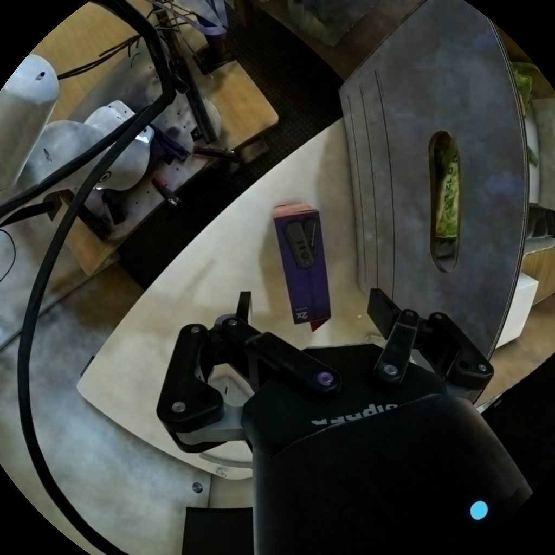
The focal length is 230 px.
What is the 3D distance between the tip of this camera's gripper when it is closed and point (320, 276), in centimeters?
5.0

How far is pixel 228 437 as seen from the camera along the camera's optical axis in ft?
0.219

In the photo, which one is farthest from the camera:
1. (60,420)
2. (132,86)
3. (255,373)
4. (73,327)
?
(73,327)

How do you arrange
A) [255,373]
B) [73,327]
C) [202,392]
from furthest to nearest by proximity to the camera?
1. [73,327]
2. [255,373]
3. [202,392]

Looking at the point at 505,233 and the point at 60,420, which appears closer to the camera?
the point at 505,233

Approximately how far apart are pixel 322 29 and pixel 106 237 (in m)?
1.009

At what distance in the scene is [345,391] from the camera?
73 mm

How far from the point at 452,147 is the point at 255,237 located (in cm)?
26.8

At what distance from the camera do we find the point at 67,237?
18.99 inches

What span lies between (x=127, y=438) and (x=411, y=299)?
3.565ft

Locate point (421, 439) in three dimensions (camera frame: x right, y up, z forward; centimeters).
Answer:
(2.6, -3.0, 2.9)

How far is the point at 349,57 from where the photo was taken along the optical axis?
55.4cm

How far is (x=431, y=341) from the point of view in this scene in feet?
0.370

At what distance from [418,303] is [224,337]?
17.3 cm

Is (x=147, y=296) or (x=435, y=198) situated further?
(x=147, y=296)

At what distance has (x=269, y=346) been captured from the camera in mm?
89

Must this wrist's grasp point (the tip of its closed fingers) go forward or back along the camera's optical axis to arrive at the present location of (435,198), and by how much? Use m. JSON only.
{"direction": "back", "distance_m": 0.034}

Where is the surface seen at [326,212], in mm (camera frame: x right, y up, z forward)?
(70, 94, 317)

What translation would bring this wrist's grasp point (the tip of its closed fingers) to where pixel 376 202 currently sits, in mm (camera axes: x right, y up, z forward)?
(87, 96, 61)

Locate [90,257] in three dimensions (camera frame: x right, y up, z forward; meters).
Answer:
(-0.543, 0.057, 0.513)

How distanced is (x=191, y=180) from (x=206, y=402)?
1.685 ft

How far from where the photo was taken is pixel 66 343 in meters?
0.674

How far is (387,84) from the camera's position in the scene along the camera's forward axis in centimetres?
13.6

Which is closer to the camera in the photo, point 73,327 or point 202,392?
point 202,392

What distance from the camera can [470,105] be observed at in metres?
0.069

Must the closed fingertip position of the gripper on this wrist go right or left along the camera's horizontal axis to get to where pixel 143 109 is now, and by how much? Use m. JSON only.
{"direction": "left", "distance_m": 0.074}

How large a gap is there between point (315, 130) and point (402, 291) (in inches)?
45.20
